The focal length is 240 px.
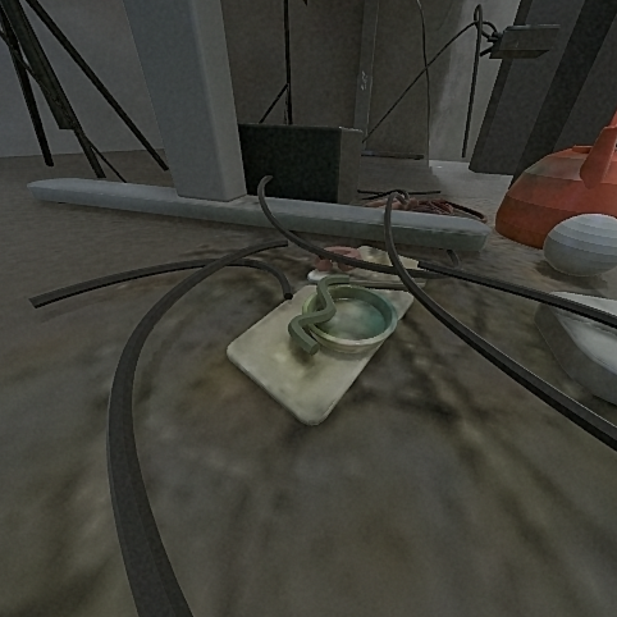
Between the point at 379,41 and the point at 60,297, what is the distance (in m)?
1.736

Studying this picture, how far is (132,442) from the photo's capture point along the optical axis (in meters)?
0.090

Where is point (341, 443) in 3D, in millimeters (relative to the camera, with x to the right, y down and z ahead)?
(16, 56, 110)

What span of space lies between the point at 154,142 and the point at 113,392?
170.6 centimetres

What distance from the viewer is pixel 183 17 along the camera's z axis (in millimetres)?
207

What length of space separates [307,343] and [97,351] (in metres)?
0.125

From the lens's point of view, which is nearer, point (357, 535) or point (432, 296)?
point (357, 535)

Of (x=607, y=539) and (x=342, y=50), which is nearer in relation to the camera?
(x=607, y=539)

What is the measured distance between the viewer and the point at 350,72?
3.882 feet

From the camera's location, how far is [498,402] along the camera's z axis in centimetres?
11.9

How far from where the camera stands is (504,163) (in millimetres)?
785

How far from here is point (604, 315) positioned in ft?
0.414

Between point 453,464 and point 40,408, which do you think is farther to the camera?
point 40,408

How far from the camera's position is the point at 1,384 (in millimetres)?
143

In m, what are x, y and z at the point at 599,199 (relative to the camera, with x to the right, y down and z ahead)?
(0.314, -0.119, 0.213)

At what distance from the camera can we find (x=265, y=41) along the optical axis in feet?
4.080

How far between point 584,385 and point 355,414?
0.128 metres

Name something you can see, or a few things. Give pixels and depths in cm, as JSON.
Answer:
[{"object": "white egg", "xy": [574, 236], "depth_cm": 18.8}, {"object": "off-white slab", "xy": [298, 357], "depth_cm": 14.0}]
